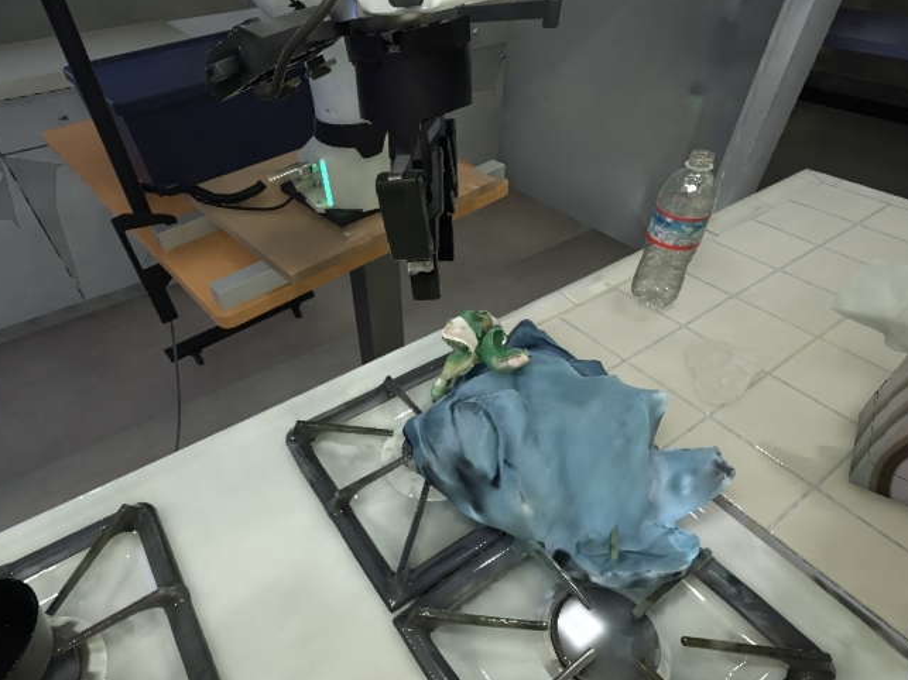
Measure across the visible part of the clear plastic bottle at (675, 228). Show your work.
Actual size ≈ 6.2 cm
Edge pixels: (651, 219), (701, 239)
Apparent size = √((701 - 651)² + (239 - 219)²) = 54 px
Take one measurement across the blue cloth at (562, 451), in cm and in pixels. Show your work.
Actual size ≈ 22.9 cm
Edge pixels: (452, 386), (677, 519)
Apparent size = √((677 - 452)² + (519 - 386)²) = 261 px
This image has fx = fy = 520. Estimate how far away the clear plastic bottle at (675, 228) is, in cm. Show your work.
Distance from the camera = focal length × actual size / apparent size = 520 × 6.2 / 54 = 59.7 cm
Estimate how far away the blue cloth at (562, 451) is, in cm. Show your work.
Distance from the camera = focal length × actual size / apparent size = 520 × 22.9 / 261 = 45.6 cm
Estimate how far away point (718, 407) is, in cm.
57.3
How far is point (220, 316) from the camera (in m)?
0.847
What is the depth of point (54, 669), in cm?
40.9
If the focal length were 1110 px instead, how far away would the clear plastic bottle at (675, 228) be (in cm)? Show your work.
Distance from the camera = focal length × actual size / apparent size = 1110 × 6.2 / 54 = 127.4 cm
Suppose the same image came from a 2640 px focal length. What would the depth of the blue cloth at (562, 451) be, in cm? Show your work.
Distance from the camera = focal length × actual size / apparent size = 2640 × 22.9 / 261 = 231.6 cm
